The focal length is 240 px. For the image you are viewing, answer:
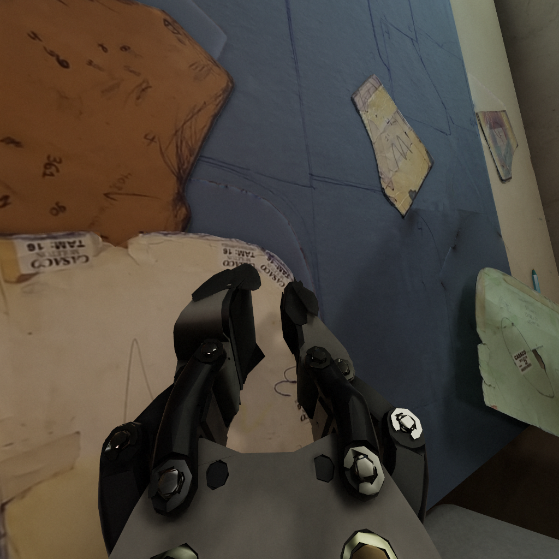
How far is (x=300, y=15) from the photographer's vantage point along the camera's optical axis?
28.9 centimetres

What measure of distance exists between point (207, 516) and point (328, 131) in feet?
1.087

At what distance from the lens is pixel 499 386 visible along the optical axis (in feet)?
0.909

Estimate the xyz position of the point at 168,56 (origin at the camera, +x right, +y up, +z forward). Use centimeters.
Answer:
(-9.5, 19.1, 20.4)

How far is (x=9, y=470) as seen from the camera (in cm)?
12.7

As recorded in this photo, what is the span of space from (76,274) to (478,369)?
48.8 cm

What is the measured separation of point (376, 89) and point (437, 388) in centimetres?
41.2

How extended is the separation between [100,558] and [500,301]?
0.479 meters

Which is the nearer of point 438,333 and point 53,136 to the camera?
point 53,136

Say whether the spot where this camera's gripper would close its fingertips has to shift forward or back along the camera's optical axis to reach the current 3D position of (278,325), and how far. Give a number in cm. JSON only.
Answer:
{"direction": "forward", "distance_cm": 8.0}

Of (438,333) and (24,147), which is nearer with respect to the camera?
(24,147)

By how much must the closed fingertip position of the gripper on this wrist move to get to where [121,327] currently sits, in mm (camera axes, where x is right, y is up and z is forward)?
(-100, -25, 27)

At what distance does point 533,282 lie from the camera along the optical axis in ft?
1.596

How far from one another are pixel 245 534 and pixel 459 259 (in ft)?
1.450

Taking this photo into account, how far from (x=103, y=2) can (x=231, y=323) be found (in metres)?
0.278

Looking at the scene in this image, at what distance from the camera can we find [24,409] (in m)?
0.133

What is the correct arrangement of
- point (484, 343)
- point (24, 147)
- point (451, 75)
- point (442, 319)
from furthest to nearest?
1. point (451, 75)
2. point (442, 319)
3. point (484, 343)
4. point (24, 147)

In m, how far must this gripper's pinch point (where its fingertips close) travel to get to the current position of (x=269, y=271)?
0.085

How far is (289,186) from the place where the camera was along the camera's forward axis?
24.5cm

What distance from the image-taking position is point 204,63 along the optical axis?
0.717 feet

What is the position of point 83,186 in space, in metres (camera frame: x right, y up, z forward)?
(-0.134, 0.064, 0.163)

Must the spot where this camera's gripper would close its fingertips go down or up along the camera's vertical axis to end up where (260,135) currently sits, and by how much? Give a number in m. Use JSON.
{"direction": "up", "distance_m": 0.151}

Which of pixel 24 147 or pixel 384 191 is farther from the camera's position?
pixel 384 191

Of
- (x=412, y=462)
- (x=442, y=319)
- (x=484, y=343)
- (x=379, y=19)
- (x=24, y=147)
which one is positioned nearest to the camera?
(x=412, y=462)

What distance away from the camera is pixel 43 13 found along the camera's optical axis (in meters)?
0.167

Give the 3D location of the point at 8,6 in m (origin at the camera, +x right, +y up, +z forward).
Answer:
(-0.180, 0.181, 0.158)

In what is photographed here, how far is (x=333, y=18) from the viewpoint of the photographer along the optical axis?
317 mm
